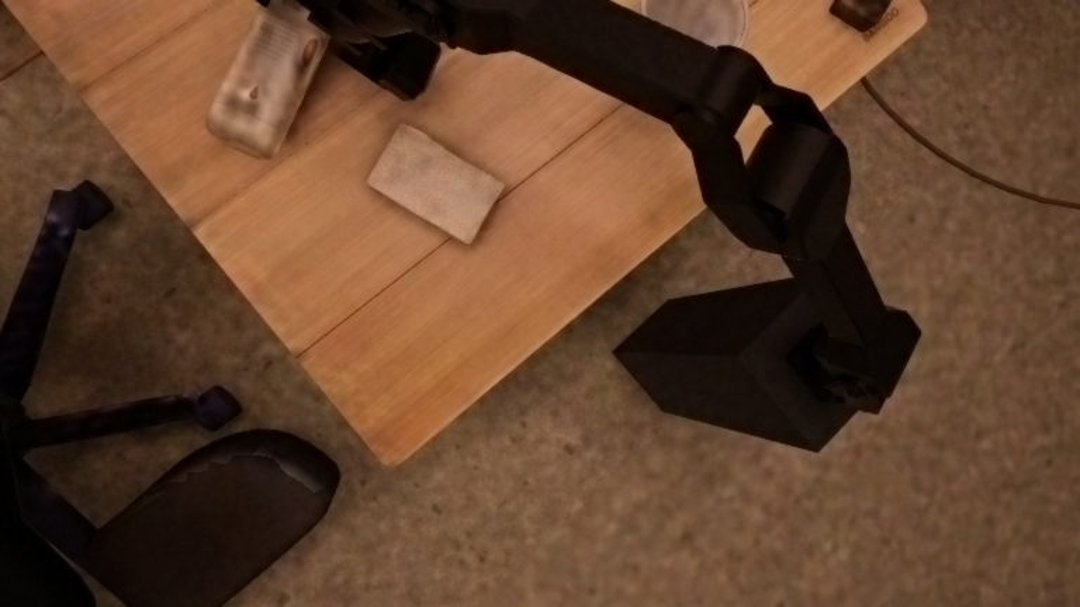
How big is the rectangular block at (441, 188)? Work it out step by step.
Physical size ≈ 11.4 cm
Edges: (382, 152), (486, 215)
Size in pixels = √((486 − 382)² + (215 − 152)²) = 122 px
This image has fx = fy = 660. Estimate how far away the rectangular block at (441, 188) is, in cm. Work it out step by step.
Distance = focal length × physical size / size in pixels = 660 × 11.4 / 122 = 61.7 cm
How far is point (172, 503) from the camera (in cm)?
82.0
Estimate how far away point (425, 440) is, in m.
0.634
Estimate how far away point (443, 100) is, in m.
0.658
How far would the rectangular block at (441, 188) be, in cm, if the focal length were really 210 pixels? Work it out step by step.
Distance = focal length × physical size / size in pixels = 210 × 11.4 / 122 = 19.6 cm
